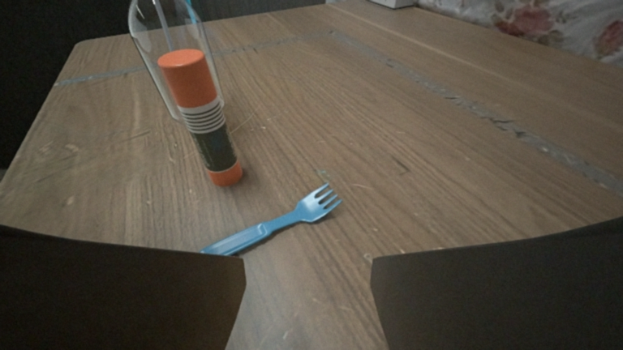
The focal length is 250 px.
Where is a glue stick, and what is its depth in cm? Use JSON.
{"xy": [211, 149], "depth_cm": 18.4}
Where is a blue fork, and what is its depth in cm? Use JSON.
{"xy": [243, 238], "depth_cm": 17.3}
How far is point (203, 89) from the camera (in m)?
0.155
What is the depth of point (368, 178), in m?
0.215
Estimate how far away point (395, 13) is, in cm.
57.5
